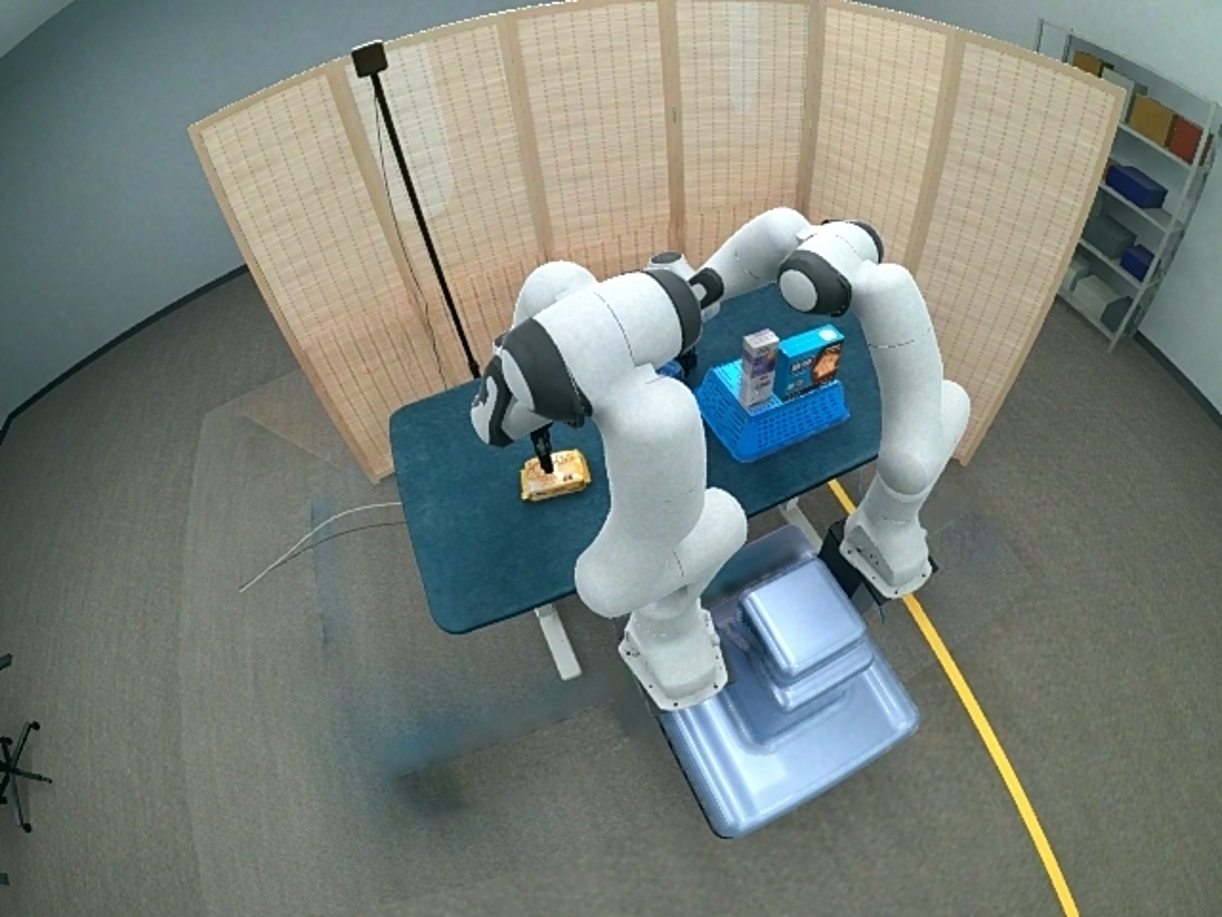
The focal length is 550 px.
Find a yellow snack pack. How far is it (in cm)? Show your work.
Pixel: (535, 490)
Opposite edges: (521, 482), (586, 467)
Size in the image = √((586 - 521)² + (482 - 467)²) = 67 px
Actual size ≈ 15.3 cm
Depth = focal length · actual size / size in the image = 550 · 15.3 / 67 = 125.6 cm
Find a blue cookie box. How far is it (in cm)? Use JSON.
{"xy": [812, 350], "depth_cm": 112.4}
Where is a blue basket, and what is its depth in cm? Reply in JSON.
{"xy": [720, 383], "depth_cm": 127.6}
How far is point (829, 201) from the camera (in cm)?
180.7
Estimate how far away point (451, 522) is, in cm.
122.3
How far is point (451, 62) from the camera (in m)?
1.298
